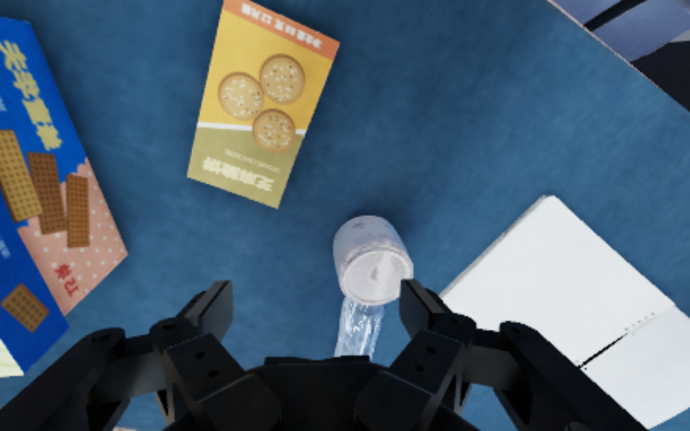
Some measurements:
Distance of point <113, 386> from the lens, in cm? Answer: 8.6 cm.
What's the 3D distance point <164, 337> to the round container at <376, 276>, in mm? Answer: 203 mm.
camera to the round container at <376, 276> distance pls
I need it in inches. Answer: 10.7 in.
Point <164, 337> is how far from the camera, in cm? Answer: 8.8 cm.
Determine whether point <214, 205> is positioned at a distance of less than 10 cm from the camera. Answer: No.
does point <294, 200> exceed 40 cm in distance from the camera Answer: No.
